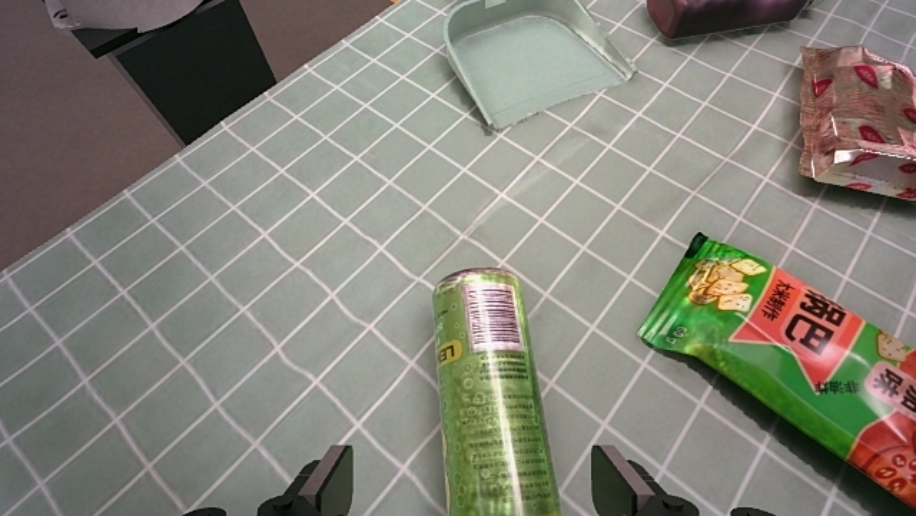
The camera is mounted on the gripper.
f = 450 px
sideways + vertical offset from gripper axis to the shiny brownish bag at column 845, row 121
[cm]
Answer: right: 28.6 cm, then up: 18.0 cm
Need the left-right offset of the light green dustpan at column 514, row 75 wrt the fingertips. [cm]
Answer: right: 4.7 cm
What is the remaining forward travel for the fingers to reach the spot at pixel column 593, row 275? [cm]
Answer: around 15.0 cm
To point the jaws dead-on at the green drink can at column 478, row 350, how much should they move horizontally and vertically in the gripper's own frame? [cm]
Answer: right: 0.6 cm, then up: 2.8 cm
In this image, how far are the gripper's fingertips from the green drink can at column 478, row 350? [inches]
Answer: around 2.9 in
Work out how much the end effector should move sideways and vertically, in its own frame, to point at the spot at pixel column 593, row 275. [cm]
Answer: right: 9.0 cm, then up: 6.5 cm
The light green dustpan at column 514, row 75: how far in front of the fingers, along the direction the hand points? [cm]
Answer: around 24.4 cm
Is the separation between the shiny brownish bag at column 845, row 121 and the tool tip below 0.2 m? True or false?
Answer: false
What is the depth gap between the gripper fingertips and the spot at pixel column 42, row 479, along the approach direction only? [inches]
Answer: around 3.8 in
